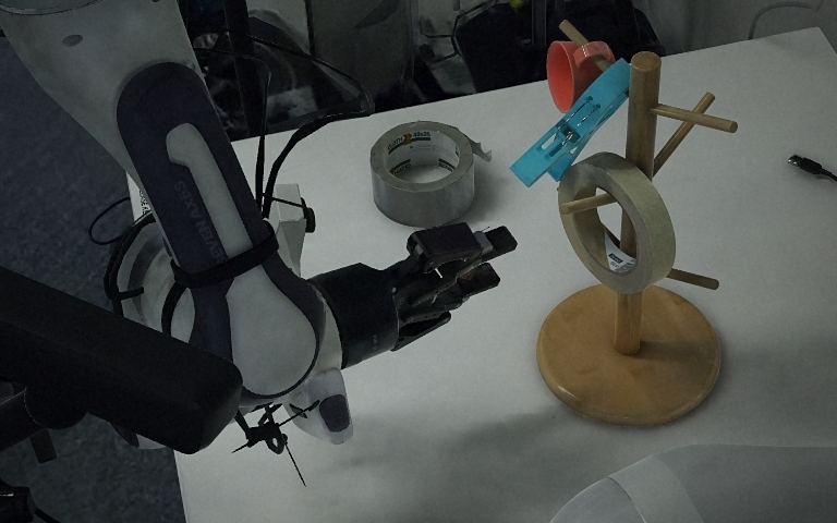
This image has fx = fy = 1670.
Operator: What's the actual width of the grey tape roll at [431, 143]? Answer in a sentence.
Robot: Side to side, the width of the grey tape roll at [431, 143] is about 0.4 ft.
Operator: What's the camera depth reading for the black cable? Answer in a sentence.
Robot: The distance between the lens and the black cable is 5.4 ft.
